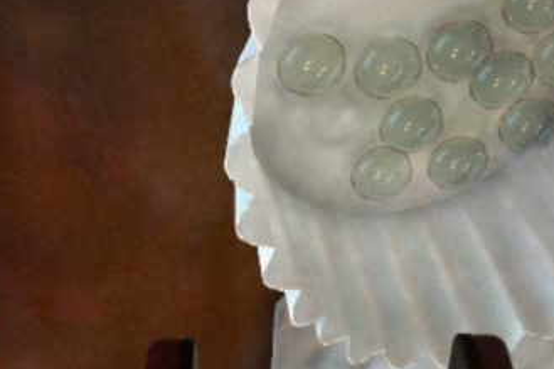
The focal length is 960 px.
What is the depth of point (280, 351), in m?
0.32
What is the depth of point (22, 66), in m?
0.24
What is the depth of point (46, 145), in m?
0.25
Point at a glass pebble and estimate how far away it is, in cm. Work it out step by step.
Pixel: (517, 133)
Edge pixels: (506, 147), (551, 102)
Apparent size = √((551 − 506)² + (147 − 102)²) = 64 px
Physical size ≈ 1.7 cm
Depth = focal length × physical size ÷ apparent size = 960 × 1.7 ÷ 64 = 25.5 cm
